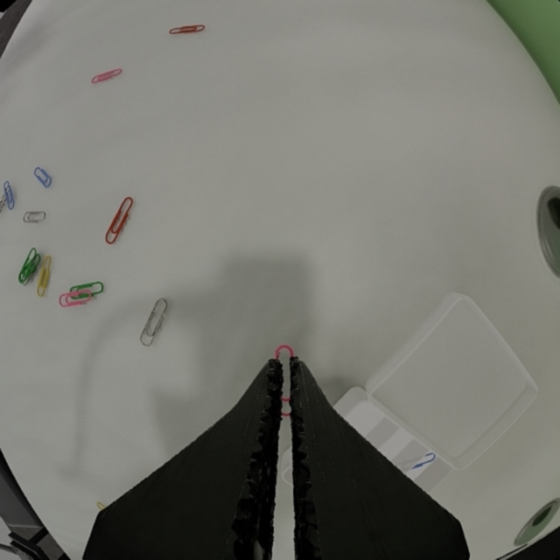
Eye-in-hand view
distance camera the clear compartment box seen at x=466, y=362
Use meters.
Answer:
0.107 meters
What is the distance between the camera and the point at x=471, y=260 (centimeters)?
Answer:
12.6 centimeters
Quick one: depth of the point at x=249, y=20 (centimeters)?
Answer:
13.4 centimeters
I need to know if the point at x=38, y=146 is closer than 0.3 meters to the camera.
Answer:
yep
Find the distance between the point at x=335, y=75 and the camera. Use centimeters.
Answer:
13.1 centimeters
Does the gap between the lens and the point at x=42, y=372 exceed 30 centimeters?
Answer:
nope
